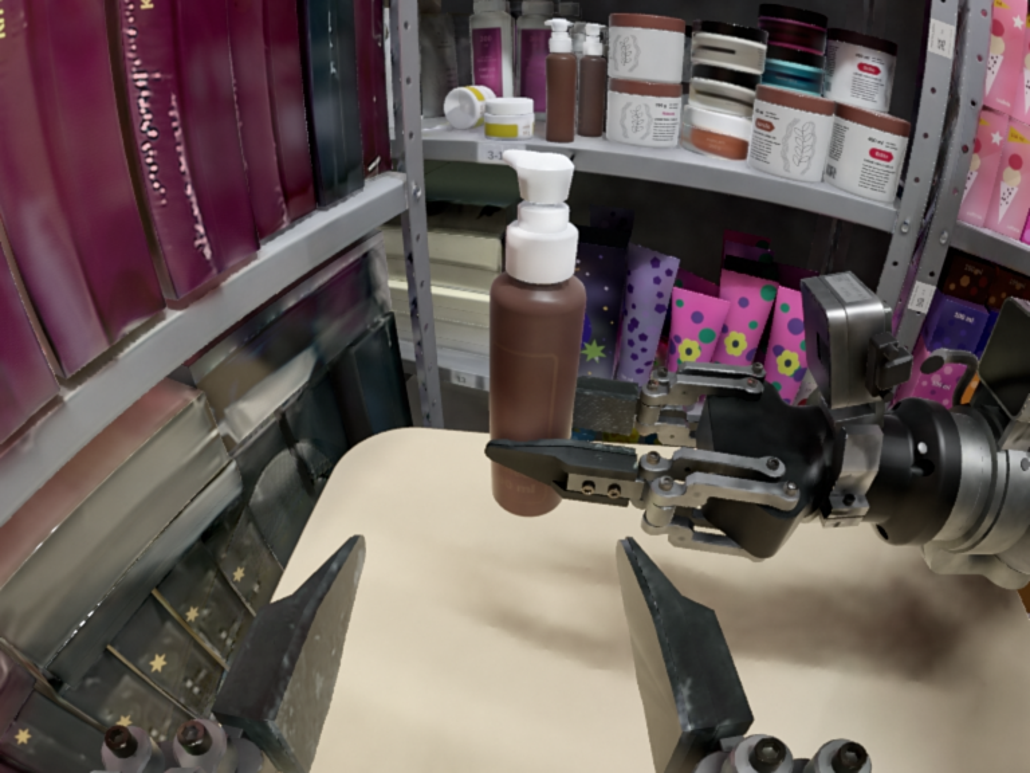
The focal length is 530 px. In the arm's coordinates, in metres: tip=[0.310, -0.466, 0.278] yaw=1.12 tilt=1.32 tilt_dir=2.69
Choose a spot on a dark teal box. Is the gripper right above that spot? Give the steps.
Dark teal box: at (333, 22)
Spot straight below the gripper: (505, 753)
Gap right in the picture ≈ -0.134 m
Gap up in the picture ≈ 0.344 m
Picture right, in the arm's axes = (cos(yaw), sin(yaw)) = (cos(1.12), sin(1.12)) = (0.436, 0.900)
Picture up, in the arm's axes = (-sin(yaw), cos(yaw)) = (-0.900, 0.436)
Move = gap right × picture right + gap up × picture up = -0.134 × (0.436, 0.900) + 0.344 × (-0.900, 0.436) = (-0.368, 0.029) m
Target = tip + move = (0.310, -0.466) + (-0.368, 0.029) = (-0.058, -0.437) m
Distance to move = √((-0.368)² + 0.029²) = 0.369 m
Lined up (within 0.02 m)? 0.369 ≥ 0.02, so no
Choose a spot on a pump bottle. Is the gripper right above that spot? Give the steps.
Pump bottle: at (525, 324)
Spot straight below the gripper: (505, 753)
Gap right in the picture ≈ 0.009 m
Gap up in the picture ≈ 0.074 m
Picture right, in the arm's axes = (cos(yaw), sin(yaw)) = (cos(1.12), sin(1.12)) = (0.436, 0.900)
Picture up, in the arm's axes = (-sin(yaw), cos(yaw)) = (-0.900, 0.436)
Move = gap right × picture right + gap up × picture up = 0.009 × (0.436, 0.900) + 0.074 × (-0.900, 0.436) = (-0.063, 0.040) m
Target = tip + move = (0.310, -0.466) + (-0.063, 0.040) = (0.247, -0.426) m
Distance to move = √((-0.063)² + 0.040²) = 0.075 m
Lined up (within 0.02 m)? 0.075 ≥ 0.02, so no
